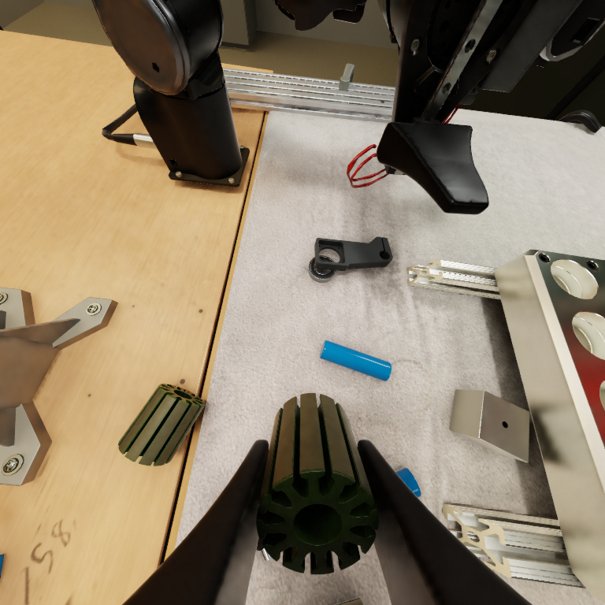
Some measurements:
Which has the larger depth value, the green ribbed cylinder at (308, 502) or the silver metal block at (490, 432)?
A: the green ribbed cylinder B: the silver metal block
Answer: B
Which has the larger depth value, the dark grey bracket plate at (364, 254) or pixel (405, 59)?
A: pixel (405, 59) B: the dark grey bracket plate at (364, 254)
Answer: B
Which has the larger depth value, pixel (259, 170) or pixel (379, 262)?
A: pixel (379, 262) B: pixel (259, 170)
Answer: B
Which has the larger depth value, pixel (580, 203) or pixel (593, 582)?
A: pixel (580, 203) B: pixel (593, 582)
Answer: A
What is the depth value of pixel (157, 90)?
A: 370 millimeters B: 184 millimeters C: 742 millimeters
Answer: B
